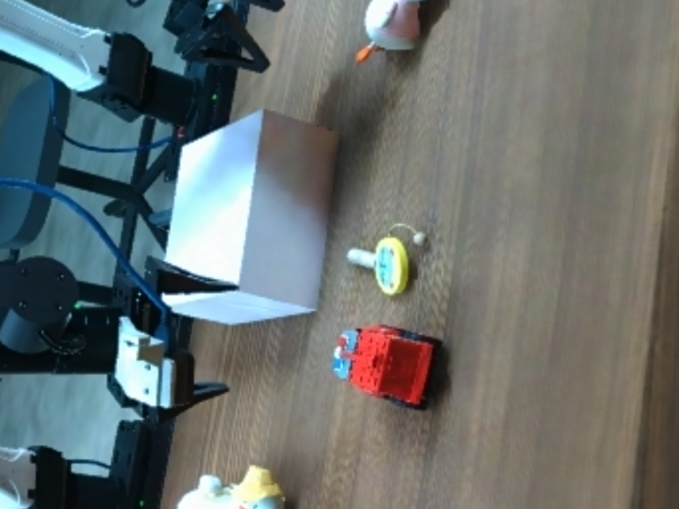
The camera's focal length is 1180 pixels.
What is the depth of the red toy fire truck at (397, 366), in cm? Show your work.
Actual span: about 8.3 cm
Edge pixels: (336, 351), (433, 375)
Span in the image = sqrt((433 - 336)^2 + (375 - 351)^2) = 100 px
Depth = focal length * actual span / span in the image = 1180 * 8.3 / 100 = 97.9 cm
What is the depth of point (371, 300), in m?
1.105
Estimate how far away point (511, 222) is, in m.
0.952
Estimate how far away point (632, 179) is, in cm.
84.6
